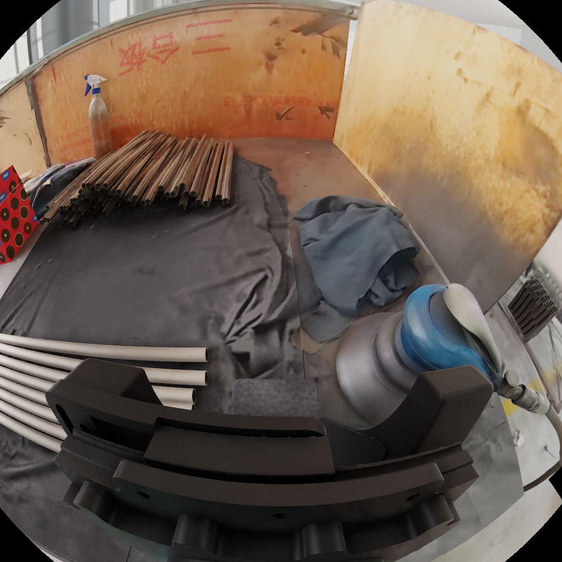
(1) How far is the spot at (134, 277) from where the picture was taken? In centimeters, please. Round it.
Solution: approx. 27cm
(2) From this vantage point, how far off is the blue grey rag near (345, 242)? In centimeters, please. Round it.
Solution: approx. 27cm
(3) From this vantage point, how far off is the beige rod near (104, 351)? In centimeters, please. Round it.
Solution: approx. 19cm
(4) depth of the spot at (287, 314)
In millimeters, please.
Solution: approx. 246mm
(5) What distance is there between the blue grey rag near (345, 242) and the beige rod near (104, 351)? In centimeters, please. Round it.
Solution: approx. 28cm
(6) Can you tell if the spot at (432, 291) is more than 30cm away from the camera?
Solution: nope
